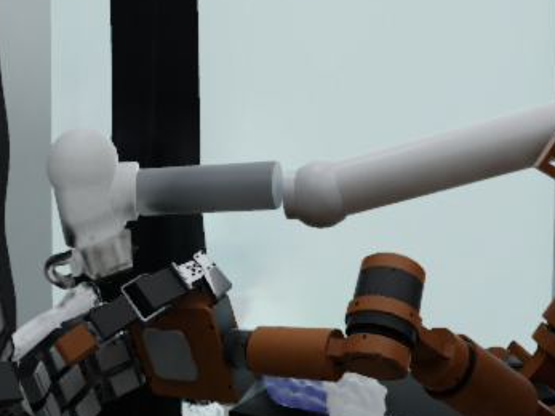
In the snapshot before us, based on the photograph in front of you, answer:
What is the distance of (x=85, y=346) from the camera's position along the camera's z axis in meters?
0.544

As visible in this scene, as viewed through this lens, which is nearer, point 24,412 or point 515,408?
point 24,412

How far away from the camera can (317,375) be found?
550mm

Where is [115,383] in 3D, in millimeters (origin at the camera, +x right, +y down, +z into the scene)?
(-188, 204, 688)

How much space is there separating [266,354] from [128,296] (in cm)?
14.4

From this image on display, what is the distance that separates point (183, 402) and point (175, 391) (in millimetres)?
1110

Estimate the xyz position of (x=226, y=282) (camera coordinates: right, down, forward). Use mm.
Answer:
(-54, 79, 627)

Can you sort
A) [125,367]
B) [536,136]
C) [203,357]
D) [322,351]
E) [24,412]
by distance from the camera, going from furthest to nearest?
[536,136], [125,367], [203,357], [322,351], [24,412]

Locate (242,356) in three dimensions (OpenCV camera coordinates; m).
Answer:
(-0.035, 0.149, 0.594)

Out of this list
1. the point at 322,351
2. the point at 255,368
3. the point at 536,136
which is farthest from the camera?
the point at 536,136

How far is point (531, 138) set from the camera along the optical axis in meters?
0.755

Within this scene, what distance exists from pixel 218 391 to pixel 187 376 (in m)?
0.038

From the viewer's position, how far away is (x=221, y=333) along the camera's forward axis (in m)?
0.610

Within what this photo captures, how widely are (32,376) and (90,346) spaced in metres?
0.081

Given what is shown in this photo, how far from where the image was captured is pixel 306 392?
1.297 meters

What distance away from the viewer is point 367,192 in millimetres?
796

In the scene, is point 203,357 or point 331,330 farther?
point 203,357

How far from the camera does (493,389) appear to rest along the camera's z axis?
58.0 cm

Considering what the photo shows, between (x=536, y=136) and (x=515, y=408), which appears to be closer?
(x=515, y=408)

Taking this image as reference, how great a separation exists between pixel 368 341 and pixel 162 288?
20.8 cm

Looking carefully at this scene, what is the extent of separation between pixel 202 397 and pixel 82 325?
0.570 feet

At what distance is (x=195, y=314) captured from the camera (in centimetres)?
60.8

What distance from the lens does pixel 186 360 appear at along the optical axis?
25.06 inches
